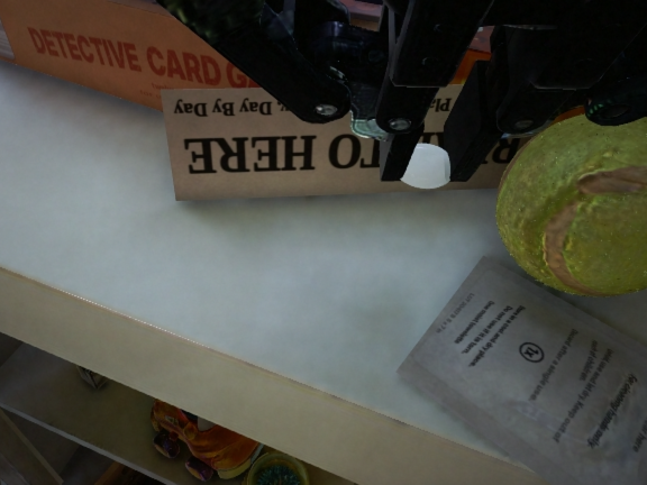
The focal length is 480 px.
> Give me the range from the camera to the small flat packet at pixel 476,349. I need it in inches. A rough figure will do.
~6 inches
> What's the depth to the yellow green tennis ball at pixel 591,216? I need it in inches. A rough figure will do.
~6 inches
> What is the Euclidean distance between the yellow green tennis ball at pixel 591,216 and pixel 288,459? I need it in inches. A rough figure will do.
~17 inches
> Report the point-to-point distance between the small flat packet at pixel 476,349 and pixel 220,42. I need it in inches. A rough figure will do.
~5 inches
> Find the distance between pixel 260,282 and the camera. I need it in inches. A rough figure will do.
~7 inches
